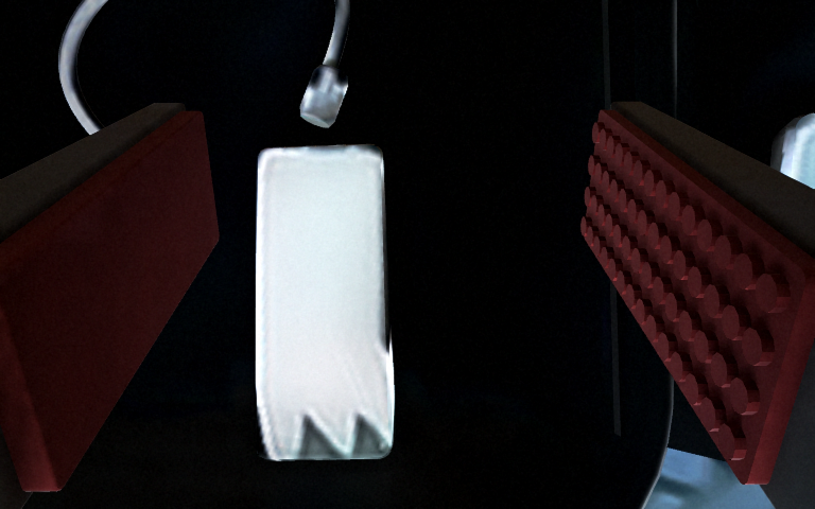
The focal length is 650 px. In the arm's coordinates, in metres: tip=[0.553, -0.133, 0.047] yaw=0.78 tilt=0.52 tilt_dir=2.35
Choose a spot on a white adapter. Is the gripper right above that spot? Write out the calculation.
White adapter: at (319, 333)
Going straight down, the gripper lands at: (399, 224)
Gap right in the picture ≈ -0.018 m
Gap up in the picture ≈ -0.028 m
Picture right, in the arm's axes = (cos(yaw), sin(yaw)) = (cos(0.78), sin(0.78)) = (0.711, 0.703)
Picture up, in the arm's axes = (-sin(yaw), cos(yaw)) = (-0.703, 0.711)
Move = gap right × picture right + gap up × picture up = -0.018 × (0.711, 0.703) + (-0.028) × (-0.703, 0.711) = (0.007, -0.033) m
Target = tip + move = (0.553, -0.133) + (0.007, -0.033) = (0.560, -0.166) m
Distance to move = √(0.007² + (-0.033)²) = 0.034 m
Lined up (within 0.02 m)? 0.034 ≥ 0.02, so no
